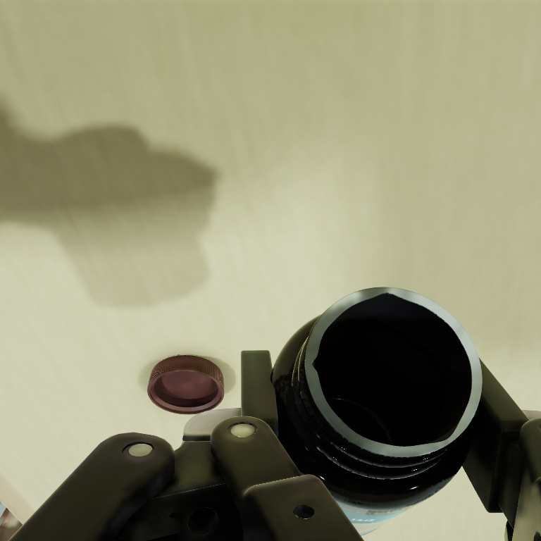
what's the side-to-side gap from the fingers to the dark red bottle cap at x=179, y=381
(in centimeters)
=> left by 6.4
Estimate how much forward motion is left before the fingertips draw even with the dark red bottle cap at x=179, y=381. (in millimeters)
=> 173
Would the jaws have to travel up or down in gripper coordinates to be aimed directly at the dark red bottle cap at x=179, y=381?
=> down
